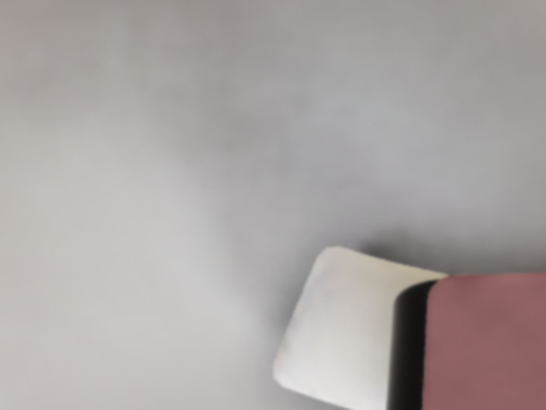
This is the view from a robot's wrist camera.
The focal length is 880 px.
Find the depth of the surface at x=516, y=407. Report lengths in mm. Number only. 88
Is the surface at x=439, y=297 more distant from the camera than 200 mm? No
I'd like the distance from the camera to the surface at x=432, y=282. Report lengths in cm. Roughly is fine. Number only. 10
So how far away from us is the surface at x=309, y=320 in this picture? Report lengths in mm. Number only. 123
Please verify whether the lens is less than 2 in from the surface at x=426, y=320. No
